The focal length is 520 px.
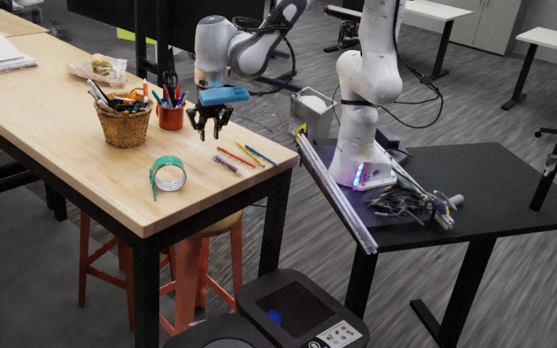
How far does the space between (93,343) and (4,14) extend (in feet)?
5.439

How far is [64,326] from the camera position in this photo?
2197 millimetres

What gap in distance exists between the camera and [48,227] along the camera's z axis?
277.1cm

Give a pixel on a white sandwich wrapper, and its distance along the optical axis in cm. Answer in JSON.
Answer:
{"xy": [75, 69], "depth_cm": 191.3}

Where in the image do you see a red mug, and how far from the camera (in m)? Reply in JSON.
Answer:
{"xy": [174, 120], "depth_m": 1.636}

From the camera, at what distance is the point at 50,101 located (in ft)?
5.711

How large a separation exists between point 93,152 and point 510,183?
1.376 meters

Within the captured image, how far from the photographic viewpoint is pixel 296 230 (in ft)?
9.849

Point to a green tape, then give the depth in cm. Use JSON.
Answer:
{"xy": [158, 182], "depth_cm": 135.1}

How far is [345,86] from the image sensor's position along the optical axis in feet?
5.034

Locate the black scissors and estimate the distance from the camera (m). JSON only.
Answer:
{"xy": [170, 75], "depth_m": 1.664}

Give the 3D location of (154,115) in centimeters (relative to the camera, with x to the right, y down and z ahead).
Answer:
(-41.7, -19.6, 174.3)

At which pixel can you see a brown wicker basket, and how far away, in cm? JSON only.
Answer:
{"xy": [115, 125], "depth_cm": 146.8}

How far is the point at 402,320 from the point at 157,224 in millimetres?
1605

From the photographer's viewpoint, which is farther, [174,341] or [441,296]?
[441,296]

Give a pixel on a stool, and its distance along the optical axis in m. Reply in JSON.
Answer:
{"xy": [84, 267], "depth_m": 2.197}

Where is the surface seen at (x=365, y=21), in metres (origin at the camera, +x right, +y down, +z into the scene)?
(0.235, -0.414, 1.409)

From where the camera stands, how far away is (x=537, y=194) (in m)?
1.638

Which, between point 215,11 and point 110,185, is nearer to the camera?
point 110,185

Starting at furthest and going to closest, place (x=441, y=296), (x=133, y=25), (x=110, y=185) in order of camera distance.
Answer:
(x=133, y=25) → (x=441, y=296) → (x=110, y=185)

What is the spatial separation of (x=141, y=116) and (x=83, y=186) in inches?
10.59

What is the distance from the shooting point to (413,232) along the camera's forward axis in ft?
4.913

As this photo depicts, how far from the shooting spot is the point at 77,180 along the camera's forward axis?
4.409 feet
